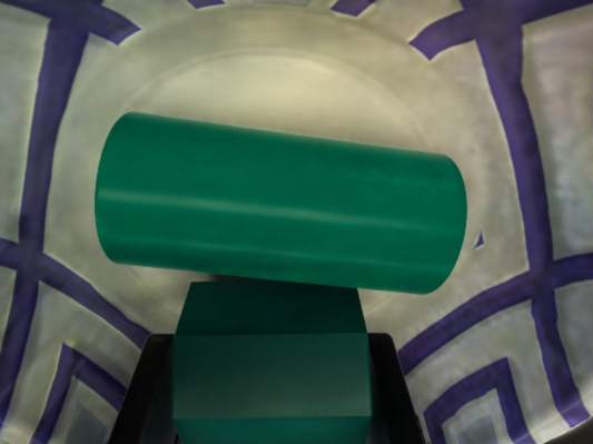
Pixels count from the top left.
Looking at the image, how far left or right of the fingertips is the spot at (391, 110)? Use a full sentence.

The TCP must translate sideways to align with the spot at (391, 110), by 2.5 centimetres right.

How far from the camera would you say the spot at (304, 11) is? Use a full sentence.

The distance between the lens and the spot at (304, 11) is 6.0 centimetres.

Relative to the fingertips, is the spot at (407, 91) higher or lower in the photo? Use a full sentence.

In the photo, the spot at (407, 91) appears higher than the fingertips.

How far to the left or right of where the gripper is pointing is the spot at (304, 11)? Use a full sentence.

For the fingers to line up with the spot at (304, 11), the hand should shift 0.7 centimetres right.

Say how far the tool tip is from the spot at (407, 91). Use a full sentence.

The spot at (407, 91) lies roughly 7.1 centimetres from the fingertips.

